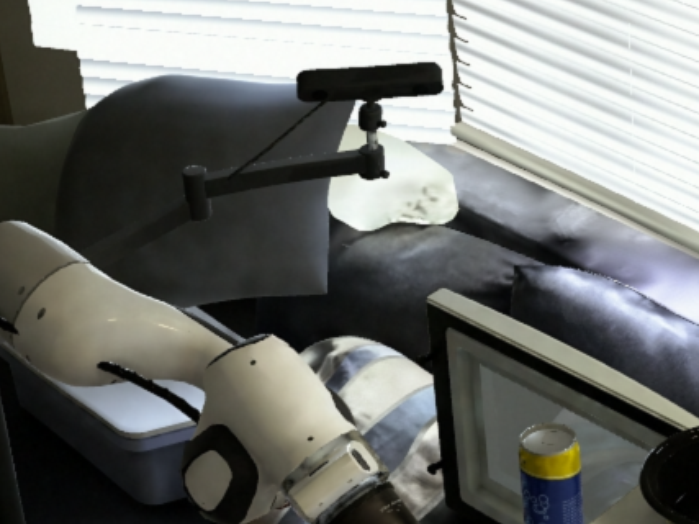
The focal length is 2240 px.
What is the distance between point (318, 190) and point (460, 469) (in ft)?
3.270

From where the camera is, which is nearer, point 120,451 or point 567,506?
point 567,506

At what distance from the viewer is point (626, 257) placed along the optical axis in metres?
3.556

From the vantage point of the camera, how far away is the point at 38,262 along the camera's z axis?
2131mm

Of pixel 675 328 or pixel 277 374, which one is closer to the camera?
pixel 277 374

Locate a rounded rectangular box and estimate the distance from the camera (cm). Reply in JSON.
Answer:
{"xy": [144, 480], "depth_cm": 358.9}

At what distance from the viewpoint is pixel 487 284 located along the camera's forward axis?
11.639 ft

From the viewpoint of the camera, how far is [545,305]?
3359 mm

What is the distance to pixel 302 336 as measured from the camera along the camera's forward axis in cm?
379.3

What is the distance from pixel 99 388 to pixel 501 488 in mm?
1186

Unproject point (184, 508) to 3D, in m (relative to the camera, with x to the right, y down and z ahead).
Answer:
(-0.268, 0.399, 3.632)

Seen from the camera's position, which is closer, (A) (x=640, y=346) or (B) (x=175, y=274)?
(A) (x=640, y=346)

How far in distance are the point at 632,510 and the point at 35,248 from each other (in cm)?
62.7

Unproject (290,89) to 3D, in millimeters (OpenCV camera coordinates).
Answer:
(-92, -271, 3521)

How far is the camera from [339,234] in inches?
147.19

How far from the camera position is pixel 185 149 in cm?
356.0

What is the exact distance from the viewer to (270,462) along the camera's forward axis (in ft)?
6.448

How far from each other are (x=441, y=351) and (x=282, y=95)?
3.387ft
